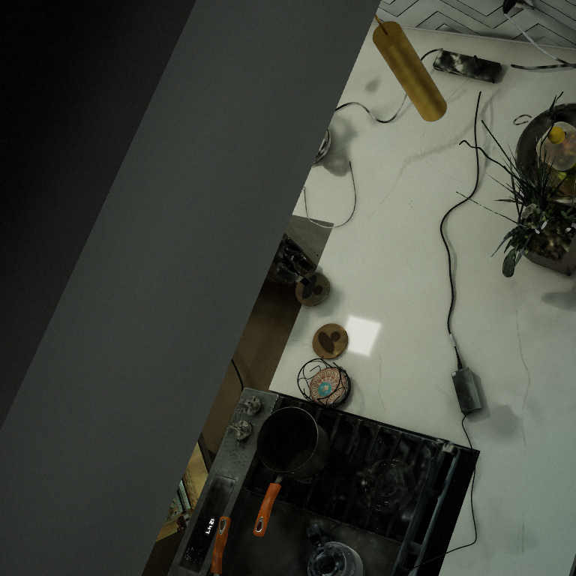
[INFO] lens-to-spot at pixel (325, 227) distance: 372 centimeters.
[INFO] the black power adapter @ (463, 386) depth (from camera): 333 centimeters.
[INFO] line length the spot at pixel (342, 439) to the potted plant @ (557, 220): 78 centimeters.
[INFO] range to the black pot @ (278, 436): 346 centimeters.
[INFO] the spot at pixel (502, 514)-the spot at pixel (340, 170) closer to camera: The spot at pixel (502, 514).
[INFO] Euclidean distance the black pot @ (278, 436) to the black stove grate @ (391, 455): 31 centimeters.
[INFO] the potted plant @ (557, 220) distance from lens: 327 centimeters.
